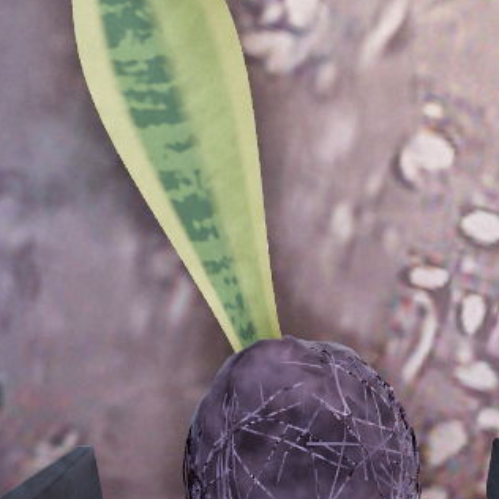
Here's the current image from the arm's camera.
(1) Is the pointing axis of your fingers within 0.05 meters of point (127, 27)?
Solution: no
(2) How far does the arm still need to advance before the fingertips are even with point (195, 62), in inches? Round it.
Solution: 2 inches
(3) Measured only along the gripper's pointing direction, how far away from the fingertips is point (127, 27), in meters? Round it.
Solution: 0.06 meters
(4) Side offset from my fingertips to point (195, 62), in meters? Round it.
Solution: left 0.02 meters
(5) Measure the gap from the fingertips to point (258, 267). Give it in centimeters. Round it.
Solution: 4 centimeters
